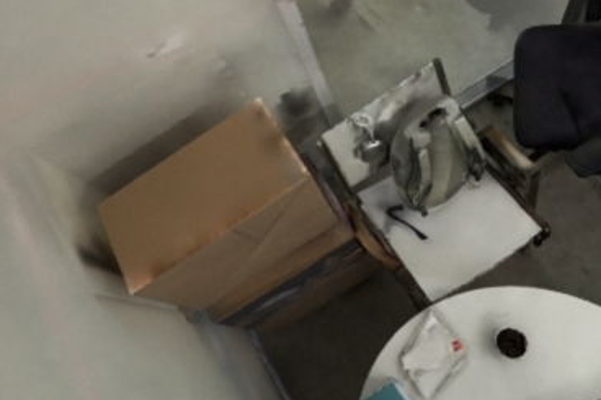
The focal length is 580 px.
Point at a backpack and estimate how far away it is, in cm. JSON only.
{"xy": [431, 133], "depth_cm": 165.5}
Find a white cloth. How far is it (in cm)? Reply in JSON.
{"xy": [420, 355], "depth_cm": 160.0}
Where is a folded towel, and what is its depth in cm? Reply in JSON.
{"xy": [430, 379], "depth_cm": 158.6}
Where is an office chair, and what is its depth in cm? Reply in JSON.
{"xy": [564, 85], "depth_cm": 203.6}
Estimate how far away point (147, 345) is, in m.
1.499
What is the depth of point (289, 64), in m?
1.757
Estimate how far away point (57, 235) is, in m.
1.407
